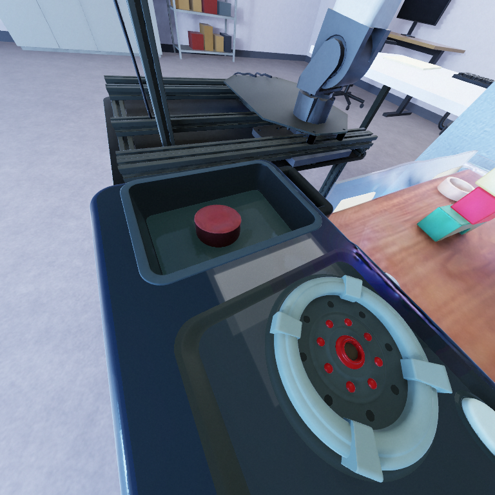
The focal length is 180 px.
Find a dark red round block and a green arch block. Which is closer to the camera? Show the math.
Dark red round block: pixel (217, 228), depth ~ 15.0 cm
Green arch block: pixel (449, 223), depth ~ 20.3 cm
Compare the depths: 15.0 < 20.3
Closer to the camera: dark red round block
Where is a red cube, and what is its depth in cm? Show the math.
Location: (469, 206)
Opposite edges: (467, 194), (486, 221)
Span in pixels = sqrt((486 - 467)**2 + (221 - 194)**2) = 33 px
True span ~ 3.7 cm
Depth = focal length * true span / span in pixels = 180 * 3.7 / 33 = 20.2 cm
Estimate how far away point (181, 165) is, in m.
0.237
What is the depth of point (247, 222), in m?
0.185
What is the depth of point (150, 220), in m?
0.174
